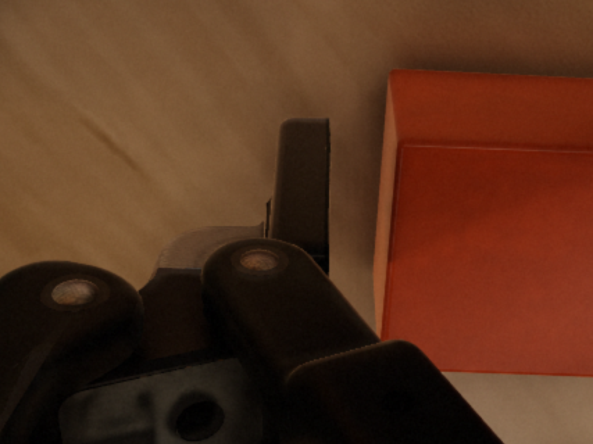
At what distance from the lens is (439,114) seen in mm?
154

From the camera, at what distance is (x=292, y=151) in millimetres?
145

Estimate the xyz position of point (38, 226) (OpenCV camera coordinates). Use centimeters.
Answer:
(-4.2, 0.1, 18.6)

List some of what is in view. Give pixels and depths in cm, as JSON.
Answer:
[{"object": "red block", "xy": [490, 188], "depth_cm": 14.9}]

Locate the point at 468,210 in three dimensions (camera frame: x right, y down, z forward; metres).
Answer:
(0.023, -0.002, 0.150)

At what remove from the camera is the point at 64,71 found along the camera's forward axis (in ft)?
0.57

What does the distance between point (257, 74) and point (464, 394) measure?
0.227 ft

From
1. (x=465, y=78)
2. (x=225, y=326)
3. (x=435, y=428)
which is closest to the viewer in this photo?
(x=435, y=428)

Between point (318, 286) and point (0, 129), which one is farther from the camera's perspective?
point (0, 129)

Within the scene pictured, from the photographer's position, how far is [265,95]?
174 millimetres

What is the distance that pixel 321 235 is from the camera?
126mm

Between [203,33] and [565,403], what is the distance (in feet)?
0.30

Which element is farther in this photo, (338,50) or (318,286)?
(338,50)

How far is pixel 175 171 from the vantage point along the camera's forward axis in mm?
180

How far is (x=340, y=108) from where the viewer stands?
174 mm

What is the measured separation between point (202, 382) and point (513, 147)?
0.182 ft

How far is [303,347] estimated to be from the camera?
102 millimetres

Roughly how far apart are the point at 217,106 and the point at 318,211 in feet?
0.16
